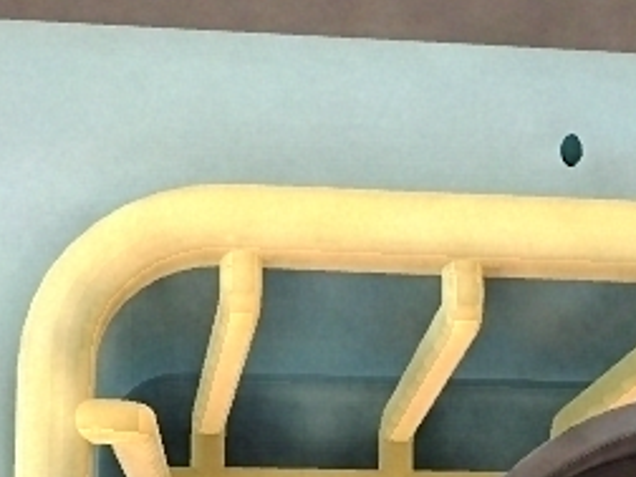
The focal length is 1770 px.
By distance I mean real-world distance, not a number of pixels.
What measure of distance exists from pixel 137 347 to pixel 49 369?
0.140 ft

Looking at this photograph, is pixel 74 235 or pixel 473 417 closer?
pixel 74 235

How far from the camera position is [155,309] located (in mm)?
218

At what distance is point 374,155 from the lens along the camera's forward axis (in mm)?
210

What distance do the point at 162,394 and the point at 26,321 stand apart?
6.3 centimetres

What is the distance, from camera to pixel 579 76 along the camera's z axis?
21.7 centimetres

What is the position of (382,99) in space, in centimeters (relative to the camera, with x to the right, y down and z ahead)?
(0.8, -1.7, 21.2)

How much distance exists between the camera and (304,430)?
0.254 metres

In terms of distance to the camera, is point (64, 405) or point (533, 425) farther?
point (533, 425)

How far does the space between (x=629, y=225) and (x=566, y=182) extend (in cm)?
1.4

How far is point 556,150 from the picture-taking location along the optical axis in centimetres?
21.4

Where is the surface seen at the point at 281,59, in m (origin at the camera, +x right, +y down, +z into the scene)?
(-0.004, -0.021, 0.212)

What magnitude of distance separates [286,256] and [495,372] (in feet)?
0.215

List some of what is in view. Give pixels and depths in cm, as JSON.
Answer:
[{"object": "yellow dish rack", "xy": [553, 246], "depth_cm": 20.0}]

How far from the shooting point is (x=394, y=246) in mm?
197

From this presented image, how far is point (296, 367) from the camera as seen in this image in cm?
24.9

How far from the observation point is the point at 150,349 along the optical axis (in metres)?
0.235

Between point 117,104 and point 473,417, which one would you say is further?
point 473,417
